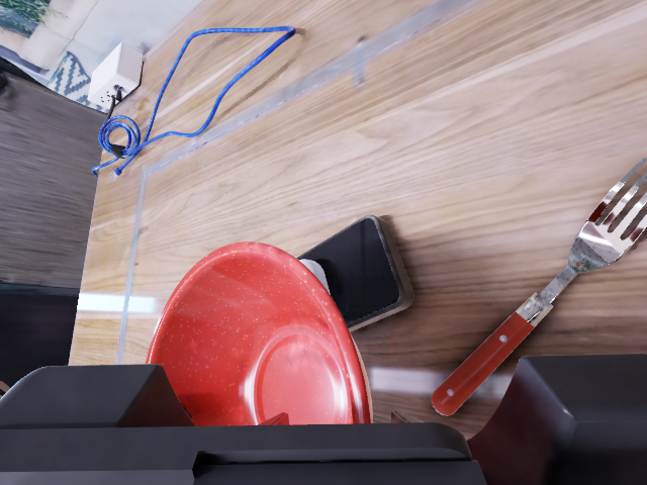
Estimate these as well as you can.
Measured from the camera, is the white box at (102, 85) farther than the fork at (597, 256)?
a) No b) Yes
b
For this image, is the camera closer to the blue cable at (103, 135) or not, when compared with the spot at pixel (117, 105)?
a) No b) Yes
b
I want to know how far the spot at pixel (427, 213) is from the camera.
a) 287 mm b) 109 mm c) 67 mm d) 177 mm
a
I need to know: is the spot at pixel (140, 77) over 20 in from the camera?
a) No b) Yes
b
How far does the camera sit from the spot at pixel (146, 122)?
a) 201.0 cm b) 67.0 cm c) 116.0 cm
b
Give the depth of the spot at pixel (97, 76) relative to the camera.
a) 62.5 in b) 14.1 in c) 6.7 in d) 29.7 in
d
